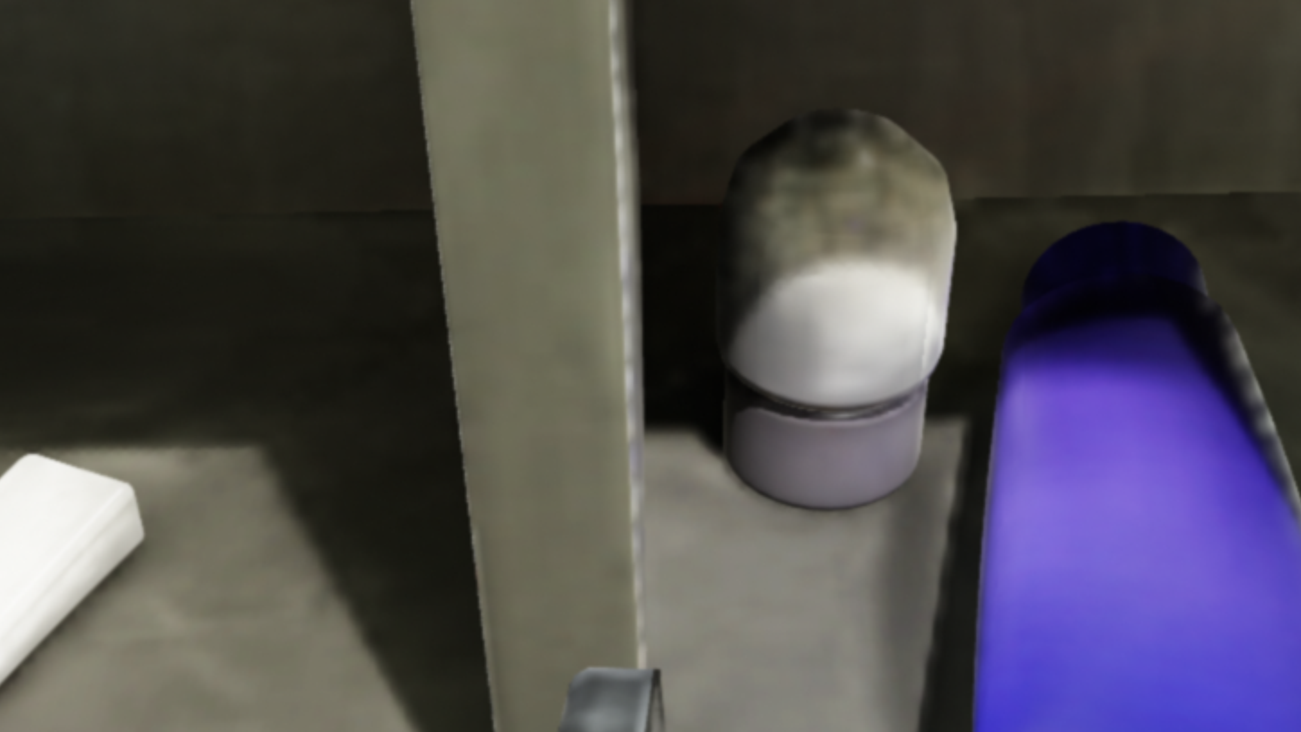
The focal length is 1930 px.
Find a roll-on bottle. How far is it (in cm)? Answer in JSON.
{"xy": [840, 418], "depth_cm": 34.8}
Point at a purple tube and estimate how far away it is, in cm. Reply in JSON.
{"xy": [1181, 564], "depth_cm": 30.1}
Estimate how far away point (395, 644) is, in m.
0.333
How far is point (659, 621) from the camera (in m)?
0.339
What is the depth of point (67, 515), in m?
0.336
